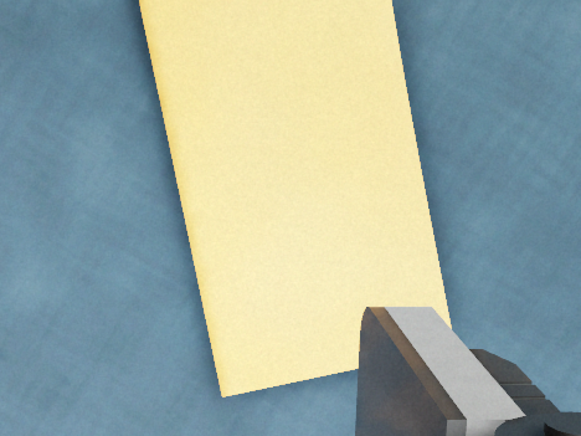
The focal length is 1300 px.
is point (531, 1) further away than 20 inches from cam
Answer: No.
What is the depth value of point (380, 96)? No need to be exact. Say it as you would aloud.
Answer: Nine inches.
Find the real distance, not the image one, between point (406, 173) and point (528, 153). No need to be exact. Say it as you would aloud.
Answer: One inch.
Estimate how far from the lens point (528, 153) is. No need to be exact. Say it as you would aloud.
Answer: Ten inches.
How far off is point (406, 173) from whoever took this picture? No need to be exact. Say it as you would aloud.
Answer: Nine inches.
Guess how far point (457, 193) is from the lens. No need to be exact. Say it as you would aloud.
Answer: Ten inches.
